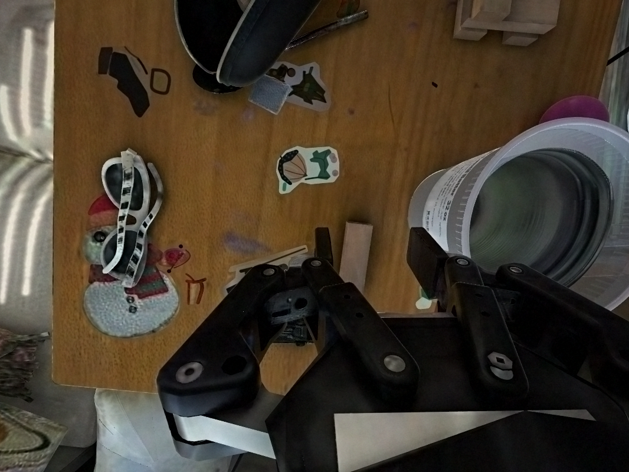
The thin rod located at (308, 37) or the wooden block located at (357, 237): which one is nearer the fingertips?
The wooden block.
From the tips of the fingers, how far is it to the surface at (529, 254) in cm?
Roughly 14.1 centimetres.
Is the surface at (86, 357) sitting left or right of the fingertips?
Left.
If the end effector travels 15 centimetres straight along where it's pointed, does it stop short of the surface at (86, 357)?
No.
How far ahead of your fingertips is the surface at (443, 98), counting only the way the gripper faces in cm?
Roughly 16.0 centimetres.
The surface at (443, 98): lateral and vertical shift needed to align the TCP in cm?
9.6 centimetres right, 7.0 centimetres up.
